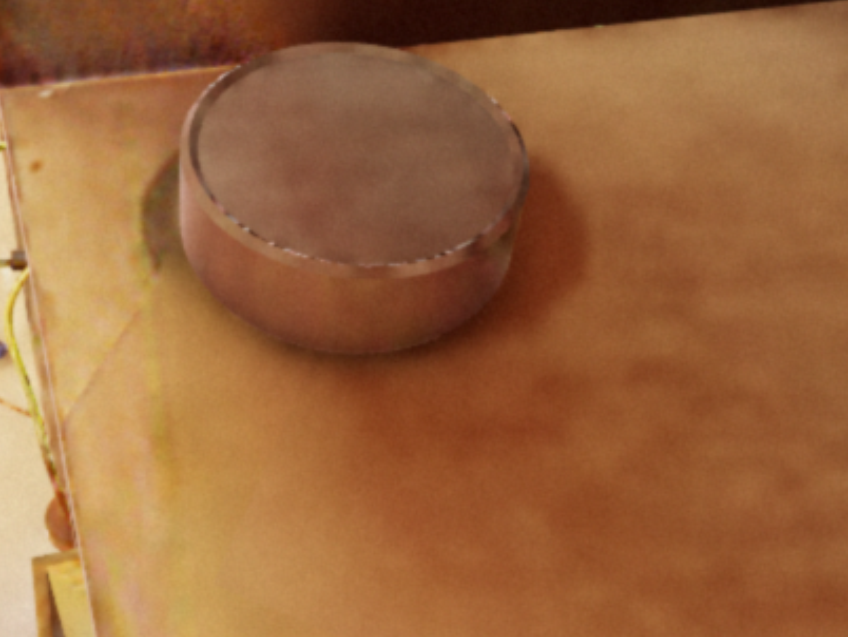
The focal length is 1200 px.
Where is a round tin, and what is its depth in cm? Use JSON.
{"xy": [393, 144], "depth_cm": 28.6}
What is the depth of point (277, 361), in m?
0.267
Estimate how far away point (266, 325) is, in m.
0.268
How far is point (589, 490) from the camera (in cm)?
25.5
